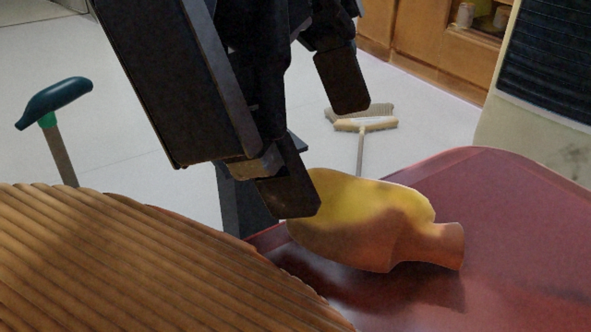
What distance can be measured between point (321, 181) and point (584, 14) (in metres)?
1.11

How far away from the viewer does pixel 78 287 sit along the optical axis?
195 mm

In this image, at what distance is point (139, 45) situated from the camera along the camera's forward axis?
0.12m

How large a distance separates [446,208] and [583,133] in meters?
1.10

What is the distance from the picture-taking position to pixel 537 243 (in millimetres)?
239

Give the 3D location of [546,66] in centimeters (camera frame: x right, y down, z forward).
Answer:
(66.5, -26.3, 113.8)

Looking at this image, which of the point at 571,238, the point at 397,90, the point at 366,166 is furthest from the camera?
the point at 397,90

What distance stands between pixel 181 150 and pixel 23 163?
1669 mm

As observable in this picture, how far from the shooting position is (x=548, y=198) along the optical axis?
270 millimetres

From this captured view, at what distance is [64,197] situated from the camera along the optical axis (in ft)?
0.80

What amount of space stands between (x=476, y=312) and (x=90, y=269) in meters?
0.18

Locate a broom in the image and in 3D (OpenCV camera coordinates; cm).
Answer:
(373, 118), at (31.2, -19.0, 171.7)

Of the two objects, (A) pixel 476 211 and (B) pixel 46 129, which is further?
(B) pixel 46 129

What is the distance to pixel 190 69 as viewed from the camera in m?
0.12

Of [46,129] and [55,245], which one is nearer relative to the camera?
[55,245]

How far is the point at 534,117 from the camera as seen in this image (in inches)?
48.01

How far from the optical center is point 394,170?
1.51m

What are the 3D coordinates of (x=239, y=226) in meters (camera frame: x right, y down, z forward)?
(-0.132, 0.143, 1.015)
